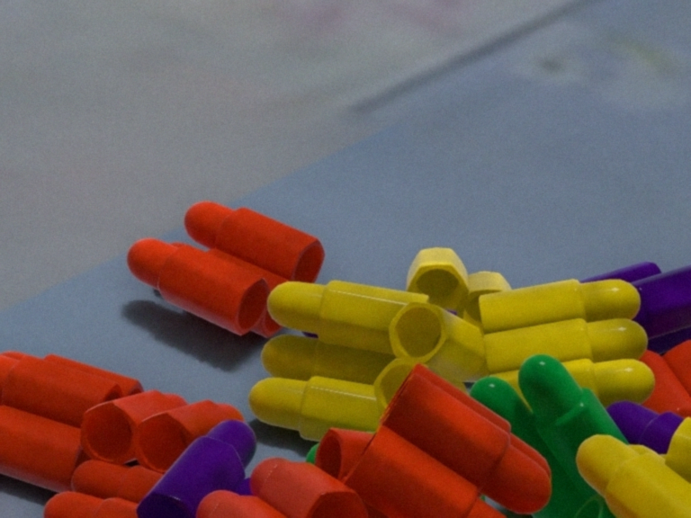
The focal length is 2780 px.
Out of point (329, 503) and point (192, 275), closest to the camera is point (329, 503).
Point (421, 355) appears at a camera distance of 26.2 inches.
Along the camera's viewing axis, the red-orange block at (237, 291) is 27.3 inches out.
